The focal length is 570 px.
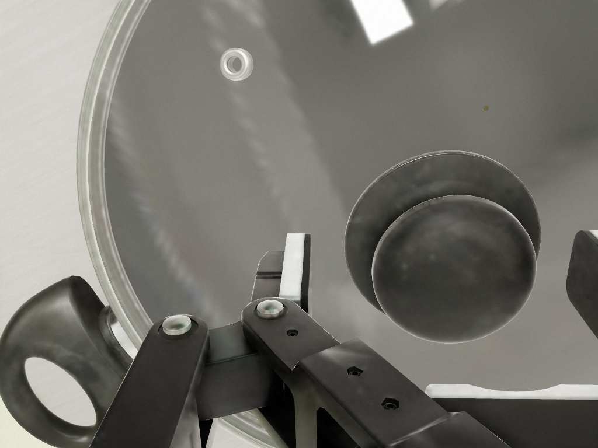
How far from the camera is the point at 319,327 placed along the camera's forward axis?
112 millimetres

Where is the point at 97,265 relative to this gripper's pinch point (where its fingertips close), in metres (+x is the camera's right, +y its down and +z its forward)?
(-0.113, 0.008, 0.041)

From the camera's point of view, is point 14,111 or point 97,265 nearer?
point 97,265

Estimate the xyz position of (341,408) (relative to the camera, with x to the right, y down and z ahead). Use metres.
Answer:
(0.006, 0.028, 0.086)

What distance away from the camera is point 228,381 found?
113mm

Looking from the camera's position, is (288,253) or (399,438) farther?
(288,253)

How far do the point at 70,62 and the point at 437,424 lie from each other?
0.276 m

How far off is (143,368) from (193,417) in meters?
0.012

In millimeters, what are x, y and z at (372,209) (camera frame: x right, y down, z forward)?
(22, -4, 173)

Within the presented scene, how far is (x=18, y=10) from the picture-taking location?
0.929 feet

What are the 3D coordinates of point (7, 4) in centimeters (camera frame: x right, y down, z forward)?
(-14.3, -10.8, 28.2)

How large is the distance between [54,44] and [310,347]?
249mm

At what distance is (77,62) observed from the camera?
11.49 inches

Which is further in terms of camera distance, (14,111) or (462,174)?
(14,111)

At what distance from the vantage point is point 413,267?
0.155m

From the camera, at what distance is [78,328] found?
0.232 metres

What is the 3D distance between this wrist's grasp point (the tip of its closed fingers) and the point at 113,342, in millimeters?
144

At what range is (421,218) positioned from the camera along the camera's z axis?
0.501ft

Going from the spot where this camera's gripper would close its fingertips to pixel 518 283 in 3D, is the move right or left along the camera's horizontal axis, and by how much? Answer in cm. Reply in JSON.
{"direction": "right", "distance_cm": 2.0}

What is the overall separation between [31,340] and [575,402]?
0.207 m

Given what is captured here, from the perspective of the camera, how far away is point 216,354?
113mm

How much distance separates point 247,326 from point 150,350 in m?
0.019

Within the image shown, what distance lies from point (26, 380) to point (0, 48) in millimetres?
167

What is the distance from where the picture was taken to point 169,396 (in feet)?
0.312

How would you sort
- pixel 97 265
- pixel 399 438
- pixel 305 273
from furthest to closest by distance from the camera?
pixel 97 265 → pixel 305 273 → pixel 399 438

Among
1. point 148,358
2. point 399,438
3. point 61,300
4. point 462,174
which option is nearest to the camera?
point 399,438

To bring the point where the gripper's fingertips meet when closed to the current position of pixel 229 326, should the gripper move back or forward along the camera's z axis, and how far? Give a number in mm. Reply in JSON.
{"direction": "back", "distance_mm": 47}
